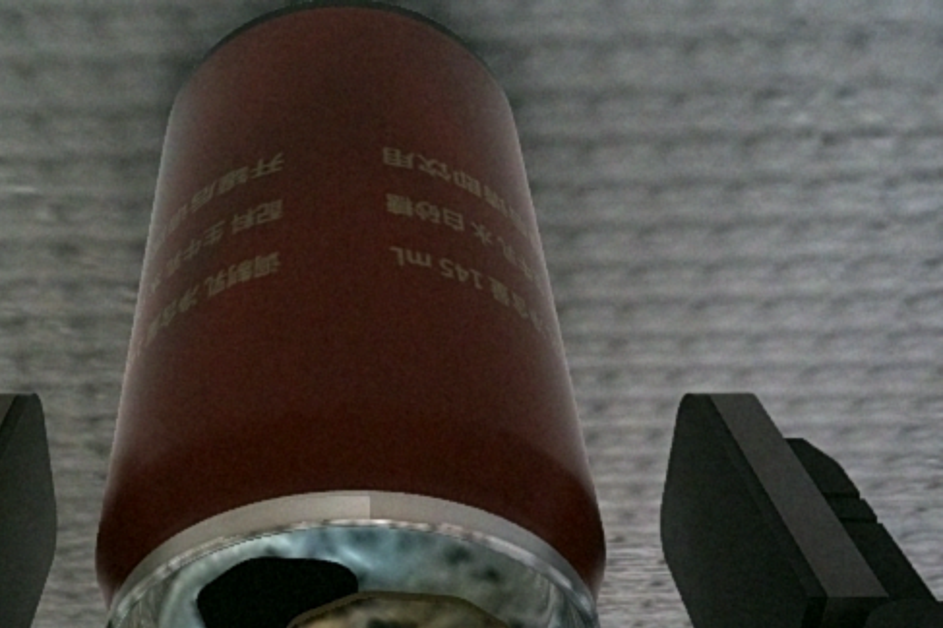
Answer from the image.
(1) Quick one: lateral offset from the jaws to point (105, 365) in centimetres? Roughly is fine. Reply in plain English.
Solution: The left/right gap between the gripper fingers and point (105, 365) measures 4 cm left.
(2) Quick one: lateral offset from the jaws to point (35, 78) in centimetres? Roughly is fine. Reply in plain English.
Solution: The left/right gap between the gripper fingers and point (35, 78) measures 5 cm left.
(3) Compute the distance along the gripper's forward axis from the finger tips to point (35, 78). Measure in centimetres. Roughly is fine. Reply in plain English.
Solution: Projected onto the approach axis, the distance from the fingertips to point (35, 78) comes to 5 cm.
(4) How far forward must the end effector still travel before its fingertips draw even with point (105, 365) in centimetres? Roughly is fine. Reply in plain English.
Solution: In the gripper's forward direction, the gap from the tips to point (105, 365) measures 7 cm.
(5) How far is point (35, 78) displaced vertically from the end effector's aim, in the end effector frame in centimetres? Roughly is fine. Reply in plain English.
Solution: In the wrist camera image, the vertical offset of point (35, 78) from the gripper's pointing line is 3 cm up.
